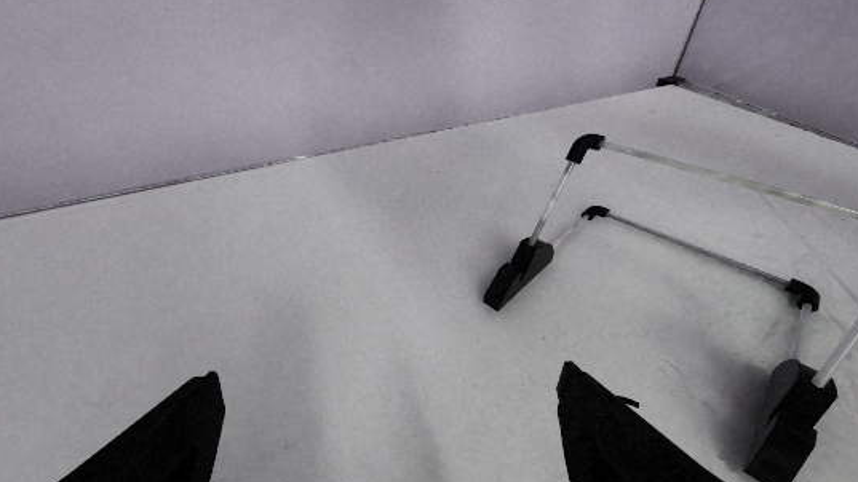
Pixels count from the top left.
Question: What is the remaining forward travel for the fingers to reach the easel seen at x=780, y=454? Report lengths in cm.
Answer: 4 cm

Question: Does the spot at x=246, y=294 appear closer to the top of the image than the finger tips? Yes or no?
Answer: yes

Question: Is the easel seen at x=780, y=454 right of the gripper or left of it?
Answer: right

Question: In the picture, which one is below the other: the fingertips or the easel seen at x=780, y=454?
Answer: the easel seen at x=780, y=454

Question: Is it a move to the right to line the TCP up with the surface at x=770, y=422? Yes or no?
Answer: yes

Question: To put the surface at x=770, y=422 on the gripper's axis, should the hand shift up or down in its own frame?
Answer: down

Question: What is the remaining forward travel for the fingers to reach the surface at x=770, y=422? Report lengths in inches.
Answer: 2 in

